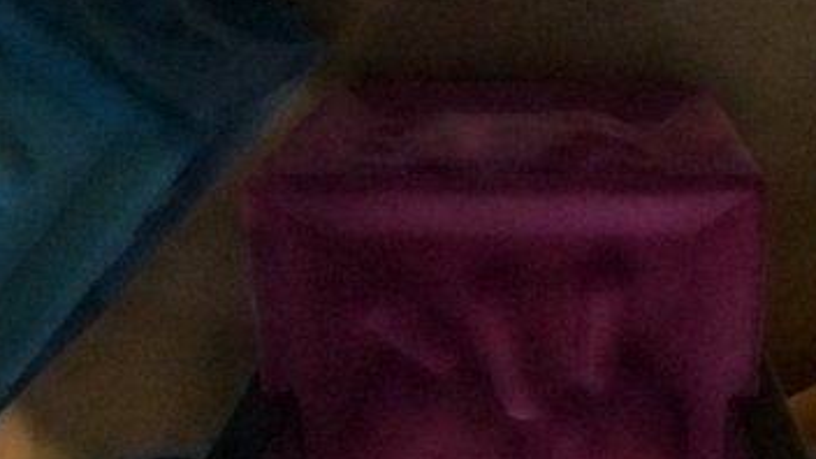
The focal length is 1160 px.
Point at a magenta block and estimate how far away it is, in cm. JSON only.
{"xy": [469, 355], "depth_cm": 12.8}
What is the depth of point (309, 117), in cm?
14.4
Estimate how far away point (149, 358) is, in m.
0.184
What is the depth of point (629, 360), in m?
0.130
